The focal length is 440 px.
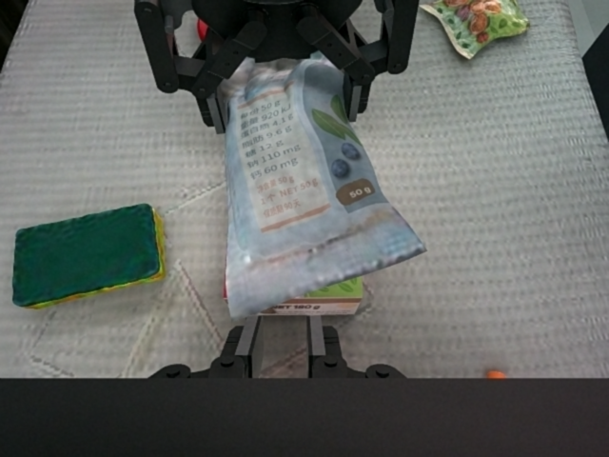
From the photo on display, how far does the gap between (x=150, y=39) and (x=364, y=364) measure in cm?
25.8

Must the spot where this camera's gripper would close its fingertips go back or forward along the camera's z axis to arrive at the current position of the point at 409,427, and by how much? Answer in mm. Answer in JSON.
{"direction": "back", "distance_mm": 164}

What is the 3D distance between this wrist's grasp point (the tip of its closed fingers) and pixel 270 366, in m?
0.14

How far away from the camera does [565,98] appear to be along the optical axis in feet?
1.45

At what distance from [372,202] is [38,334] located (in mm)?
273

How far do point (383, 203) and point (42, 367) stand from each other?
0.28 m

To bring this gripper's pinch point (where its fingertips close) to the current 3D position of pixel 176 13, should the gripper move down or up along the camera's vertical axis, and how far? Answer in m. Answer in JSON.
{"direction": "up", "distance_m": 0.157}

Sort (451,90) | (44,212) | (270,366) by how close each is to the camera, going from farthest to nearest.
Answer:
(451,90), (44,212), (270,366)

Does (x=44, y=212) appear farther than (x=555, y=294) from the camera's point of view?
Yes

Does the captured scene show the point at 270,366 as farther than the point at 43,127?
No

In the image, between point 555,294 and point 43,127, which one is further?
point 43,127

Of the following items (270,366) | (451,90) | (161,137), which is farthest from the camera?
(451,90)

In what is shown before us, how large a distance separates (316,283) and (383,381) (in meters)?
0.21

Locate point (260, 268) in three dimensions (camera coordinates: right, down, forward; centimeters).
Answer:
(-2.6, 2.3, 25.7)

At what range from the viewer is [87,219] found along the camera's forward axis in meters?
0.34

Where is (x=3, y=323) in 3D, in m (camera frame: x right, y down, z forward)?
(-0.234, 0.073, 0.340)

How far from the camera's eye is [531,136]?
0.42 m

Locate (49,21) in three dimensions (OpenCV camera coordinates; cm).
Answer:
(-27.7, -22.4, 47.4)

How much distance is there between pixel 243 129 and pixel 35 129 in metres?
0.27

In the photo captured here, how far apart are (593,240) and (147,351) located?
1.244 ft

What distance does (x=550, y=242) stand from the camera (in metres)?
0.38

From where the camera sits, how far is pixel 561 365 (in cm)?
33.3

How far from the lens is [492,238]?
1.233 ft

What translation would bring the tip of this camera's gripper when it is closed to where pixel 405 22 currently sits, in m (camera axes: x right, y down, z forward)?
(0.062, -0.158, 0.027)

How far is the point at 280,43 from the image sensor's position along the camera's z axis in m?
0.23

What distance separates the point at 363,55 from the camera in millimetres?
259

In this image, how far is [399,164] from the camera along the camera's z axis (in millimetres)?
406
